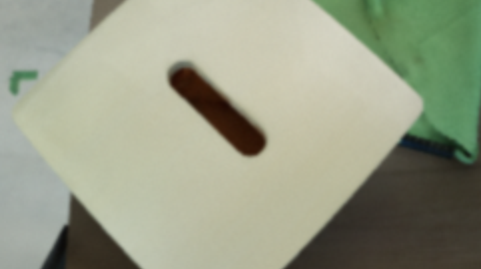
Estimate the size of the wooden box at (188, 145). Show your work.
Actual size ≈ 15.0 cm
Edge pixels: (105, 229), (325, 10)
Size in the image = √((325 − 105)² + (229 − 10)²) = 310 px
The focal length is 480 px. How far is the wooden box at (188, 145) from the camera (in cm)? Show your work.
Depth = focal length × actual size ÷ size in the image = 480 × 15.0 ÷ 310 = 23.2 cm
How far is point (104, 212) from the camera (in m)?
0.21
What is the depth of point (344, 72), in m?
0.22
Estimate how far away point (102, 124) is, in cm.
22.5
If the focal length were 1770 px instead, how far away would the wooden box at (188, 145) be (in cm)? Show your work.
Depth = focal length × actual size ÷ size in the image = 1770 × 15.0 ÷ 310 = 85.6 cm
